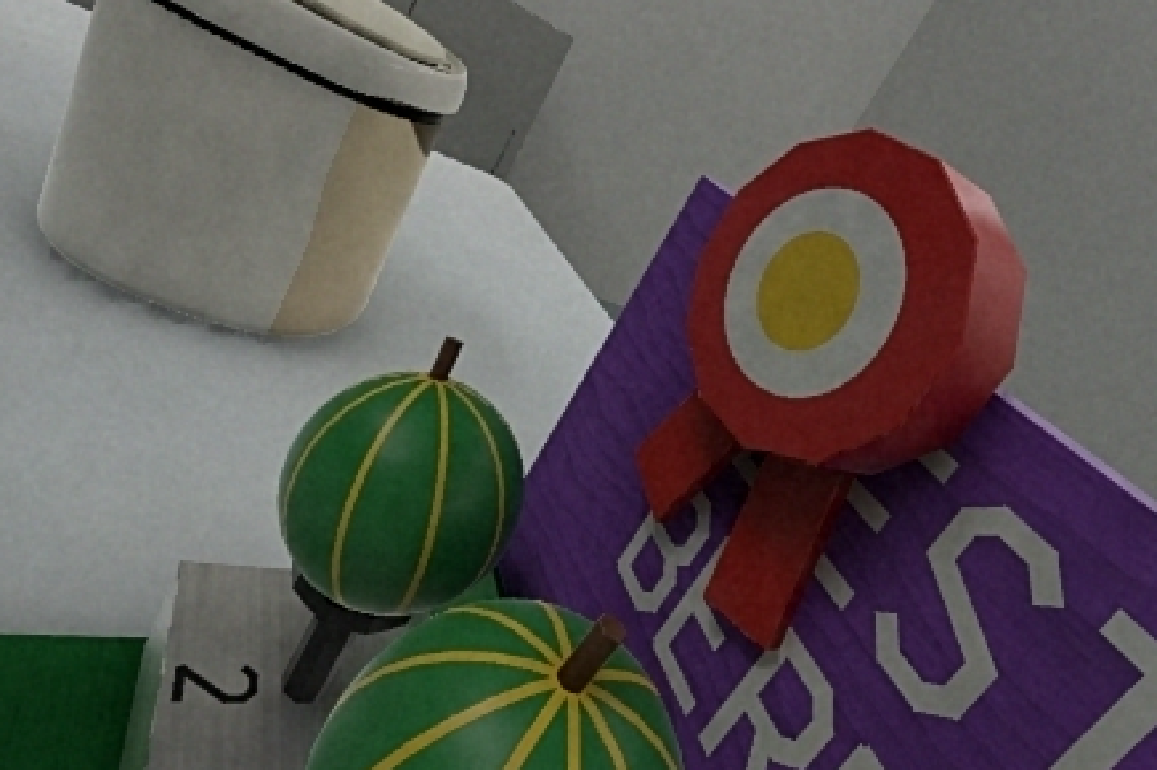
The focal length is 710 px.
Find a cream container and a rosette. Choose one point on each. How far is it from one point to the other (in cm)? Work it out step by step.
Cream container: pixel (181, 163), depth ≈ 24.7 cm
Rosette: pixel (890, 304), depth ≈ 7.6 cm
Gap across the image ≈ 19.0 cm
Depth gap = 24.7 − 7.6 = 17.1 cm
Straight-line distance = √(gap across the image² + depth gap²) = √(19.0² + 17.1²) = 25.6 cm
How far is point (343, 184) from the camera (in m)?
0.27
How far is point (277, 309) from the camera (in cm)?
28.0
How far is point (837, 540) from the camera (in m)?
0.09
